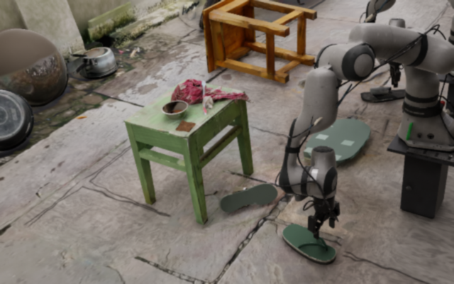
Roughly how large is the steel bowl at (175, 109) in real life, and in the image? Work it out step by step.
Physical size: about 10.4 cm
Edge pixels: (161, 110), (186, 110)
Size in the image = 186 - 161 = 25 px
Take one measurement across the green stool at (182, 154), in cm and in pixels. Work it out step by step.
Physical size: about 50.8 cm
Edge pixels: (136, 167), (249, 136)
Size in the image = sqrt((249 - 136)^2 + (167 - 136)^2) = 117 px
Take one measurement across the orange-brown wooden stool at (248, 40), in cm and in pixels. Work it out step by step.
Physical size: about 64.2 cm
Edge pixels: (205, 39), (305, 42)
Size in the image = sqrt((305 - 205)^2 + (42 - 39)^2) = 100 px
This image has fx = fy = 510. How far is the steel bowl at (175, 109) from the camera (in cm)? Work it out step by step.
Depth = focal length * physical size / size in the image = 510 * 10.4 / 25 = 212.2 cm
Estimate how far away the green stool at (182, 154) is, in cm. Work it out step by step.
Depth = focal length * physical size / size in the image = 510 * 50.8 / 117 = 221.4 cm
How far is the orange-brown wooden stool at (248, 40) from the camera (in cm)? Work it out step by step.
Depth = focal length * physical size / size in the image = 510 * 64.2 / 100 = 327.4 cm
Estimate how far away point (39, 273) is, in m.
1.988
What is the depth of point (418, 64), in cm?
164.1
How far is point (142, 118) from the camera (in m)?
2.056
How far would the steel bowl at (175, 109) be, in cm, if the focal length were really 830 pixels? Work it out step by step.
Depth = focal length * physical size / size in the image = 830 * 10.4 / 25 = 345.3 cm
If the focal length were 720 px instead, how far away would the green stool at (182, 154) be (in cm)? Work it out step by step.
Depth = focal length * physical size / size in the image = 720 * 50.8 / 117 = 312.6 cm
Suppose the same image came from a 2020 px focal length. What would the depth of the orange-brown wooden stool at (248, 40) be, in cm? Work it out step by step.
Depth = focal length * physical size / size in the image = 2020 * 64.2 / 100 = 1296.8 cm
